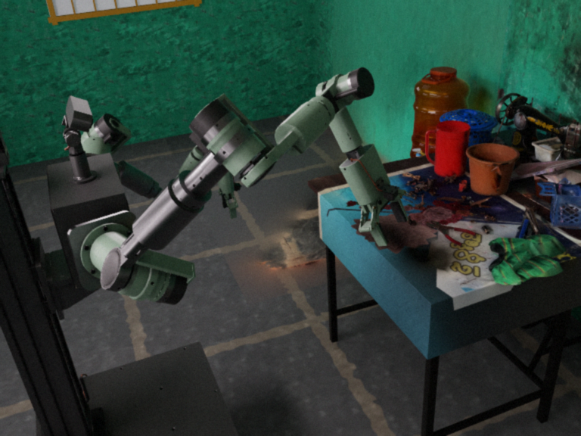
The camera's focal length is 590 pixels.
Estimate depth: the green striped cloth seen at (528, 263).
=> Approx. 5.6 feet.
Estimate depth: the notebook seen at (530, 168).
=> Approx. 6.9 feet.
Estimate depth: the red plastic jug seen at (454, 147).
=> Approx. 7.1 feet.
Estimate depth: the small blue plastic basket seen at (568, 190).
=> Approx. 6.2 feet.
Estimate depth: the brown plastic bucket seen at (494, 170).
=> Approx. 6.6 feet.
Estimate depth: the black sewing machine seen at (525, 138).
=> Approx. 7.6 feet.
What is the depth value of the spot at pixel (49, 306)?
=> Approx. 4.9 feet.
